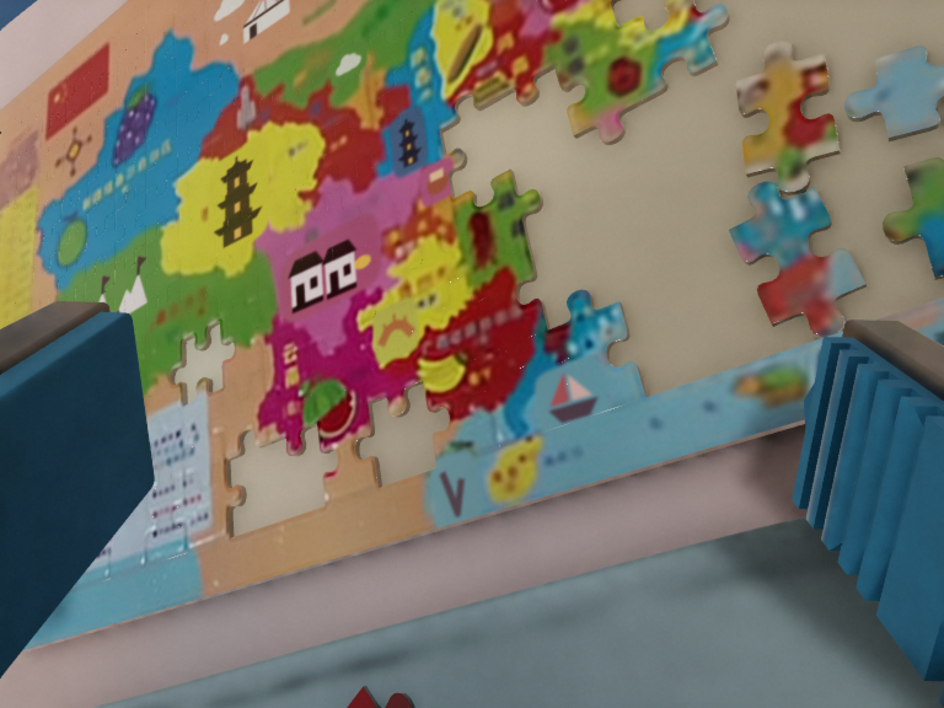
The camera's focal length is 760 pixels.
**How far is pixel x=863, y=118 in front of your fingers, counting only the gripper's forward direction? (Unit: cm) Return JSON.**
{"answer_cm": 10.5}

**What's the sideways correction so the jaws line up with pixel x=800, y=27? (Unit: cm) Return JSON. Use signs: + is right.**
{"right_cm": 8.0}

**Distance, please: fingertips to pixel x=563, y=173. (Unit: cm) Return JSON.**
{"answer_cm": 14.5}

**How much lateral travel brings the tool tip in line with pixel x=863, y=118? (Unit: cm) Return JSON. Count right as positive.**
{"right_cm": 8.8}

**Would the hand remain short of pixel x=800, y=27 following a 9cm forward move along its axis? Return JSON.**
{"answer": true}

